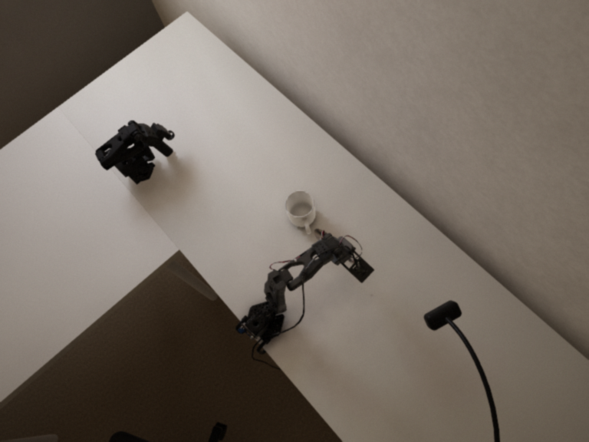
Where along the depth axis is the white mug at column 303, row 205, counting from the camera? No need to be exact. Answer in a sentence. It's roughly 1.4 metres from the lens.
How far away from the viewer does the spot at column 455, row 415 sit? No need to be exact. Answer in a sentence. I'd say 1.1 metres.
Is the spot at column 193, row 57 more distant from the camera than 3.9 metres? No.
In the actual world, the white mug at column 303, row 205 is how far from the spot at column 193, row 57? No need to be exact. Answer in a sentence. It's about 0.7 metres.
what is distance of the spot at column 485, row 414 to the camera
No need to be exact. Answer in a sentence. Its depth is about 1.1 metres.
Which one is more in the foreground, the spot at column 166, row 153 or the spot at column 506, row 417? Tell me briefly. the spot at column 506, row 417
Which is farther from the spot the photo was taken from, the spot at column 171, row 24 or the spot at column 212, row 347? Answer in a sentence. That's the spot at column 212, row 347.
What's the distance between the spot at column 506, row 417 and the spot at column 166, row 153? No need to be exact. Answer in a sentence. That's roughly 1.2 metres.
